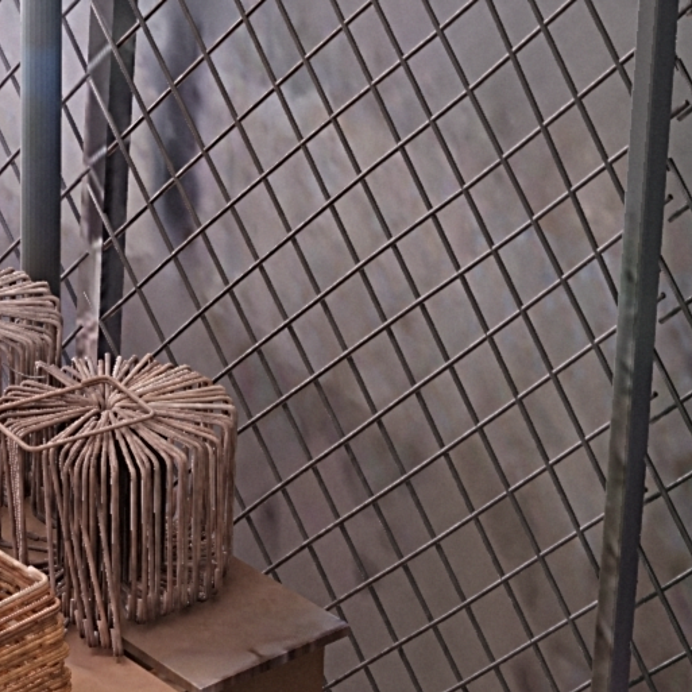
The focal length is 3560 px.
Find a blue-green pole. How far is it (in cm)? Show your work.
Pixel: (35, 29)
Opposite edges: (20, 151), (62, 151)
Size in pixels = 62 − 20 = 42 px
True size ≈ 4.5 cm
Depth = focal length × true size / size in pixels = 3560 × 4.5 / 42 = 381.4 cm
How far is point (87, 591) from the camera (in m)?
3.49
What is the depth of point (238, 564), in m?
3.66
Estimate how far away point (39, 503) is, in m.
3.72
